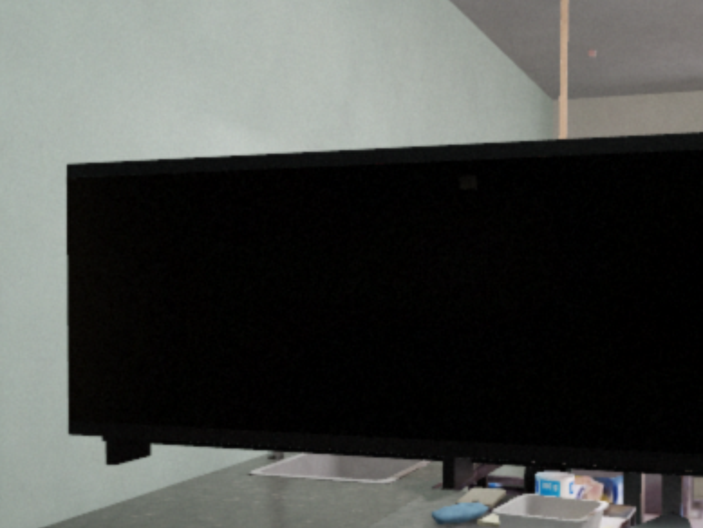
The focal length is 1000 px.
Straight-line distance, the surface at 136,357 to the surface at 452,377? Roughly is fine.
2 feet
If I'm looking through this camera, how far away is the surface at 637,471? Roughly is fine.
5 feet
What depth would a depth sensor at the camera report for the surface at 371,282? Roughly is fine.
5 feet
distance from camera to the surface at 452,377? Roughly is fine.
5 feet
Estimate the distance from the camera to the surface at 436,199. Roughly is fine.
5 feet
Quick one: depth of the surface at 431,178? Roughly is fine.
5 feet
